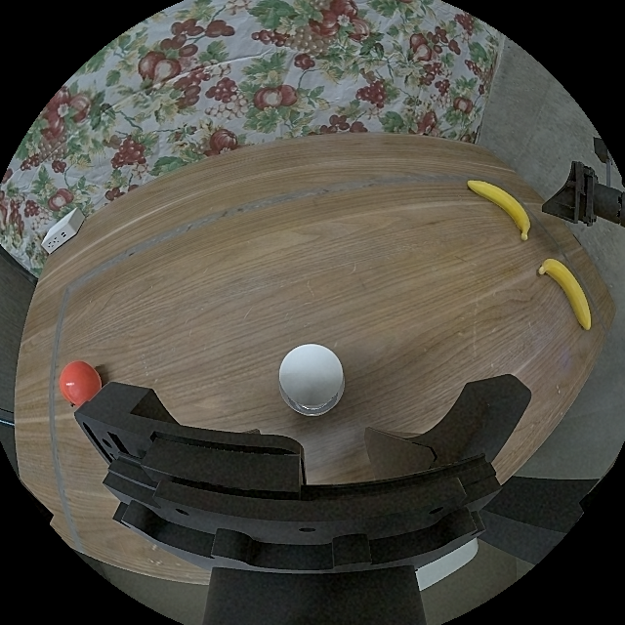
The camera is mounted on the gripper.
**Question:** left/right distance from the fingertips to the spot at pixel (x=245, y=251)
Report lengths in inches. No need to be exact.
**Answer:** left: 3 inches

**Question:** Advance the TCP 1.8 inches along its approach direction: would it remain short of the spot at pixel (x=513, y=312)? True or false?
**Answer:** true

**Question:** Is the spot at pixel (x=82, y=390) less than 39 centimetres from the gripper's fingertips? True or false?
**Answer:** true

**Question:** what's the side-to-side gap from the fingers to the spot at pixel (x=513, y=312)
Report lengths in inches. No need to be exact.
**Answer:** right: 11 inches

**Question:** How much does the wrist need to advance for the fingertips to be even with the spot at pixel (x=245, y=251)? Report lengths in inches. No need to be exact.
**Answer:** 7 inches

